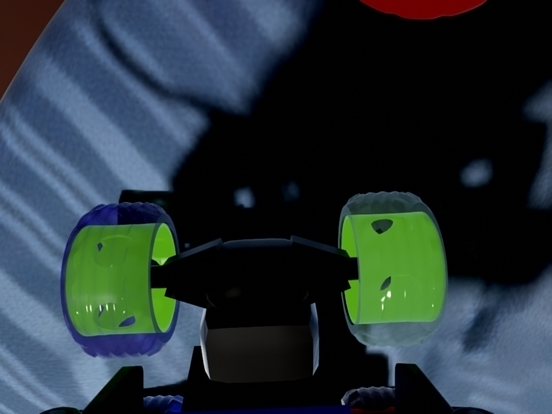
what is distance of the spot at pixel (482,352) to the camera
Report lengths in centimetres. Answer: Estimated at 21.2cm.
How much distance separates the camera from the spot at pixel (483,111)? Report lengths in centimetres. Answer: I'd estimate 18.8cm.
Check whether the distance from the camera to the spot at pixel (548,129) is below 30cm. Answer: Yep
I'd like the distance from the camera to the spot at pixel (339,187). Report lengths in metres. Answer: The spot at pixel (339,187) sits about 0.211m away.
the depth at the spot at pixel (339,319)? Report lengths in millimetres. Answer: It's roughly 217mm from the lens.
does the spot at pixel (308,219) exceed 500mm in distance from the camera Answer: Nope
